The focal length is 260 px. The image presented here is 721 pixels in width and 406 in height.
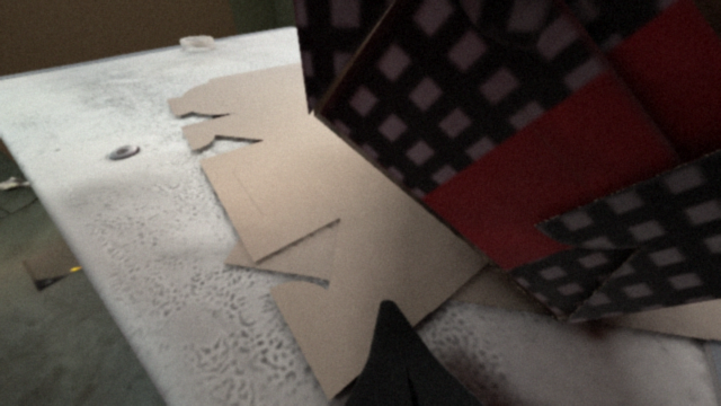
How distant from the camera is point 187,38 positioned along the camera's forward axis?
1.759 ft

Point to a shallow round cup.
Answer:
(196, 46)

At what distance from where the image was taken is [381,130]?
0.081 meters

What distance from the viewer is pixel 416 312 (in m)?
0.124

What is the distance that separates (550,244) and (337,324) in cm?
9.2

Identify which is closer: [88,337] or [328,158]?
[328,158]

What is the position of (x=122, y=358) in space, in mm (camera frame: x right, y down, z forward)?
(-806, 524, 878)

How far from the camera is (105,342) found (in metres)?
0.916

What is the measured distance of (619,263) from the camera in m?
0.088

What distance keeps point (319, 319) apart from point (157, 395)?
3.477 feet

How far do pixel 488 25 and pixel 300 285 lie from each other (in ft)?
0.417

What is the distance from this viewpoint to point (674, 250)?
0.255 feet

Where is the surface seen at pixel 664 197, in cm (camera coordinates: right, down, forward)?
(8.1, -0.1, 6.9)

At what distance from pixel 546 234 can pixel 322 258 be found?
107 millimetres

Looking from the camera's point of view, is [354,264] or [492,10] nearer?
[492,10]

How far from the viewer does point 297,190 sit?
192 mm

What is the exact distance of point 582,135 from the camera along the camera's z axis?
6.7 cm

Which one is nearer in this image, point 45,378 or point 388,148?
point 388,148
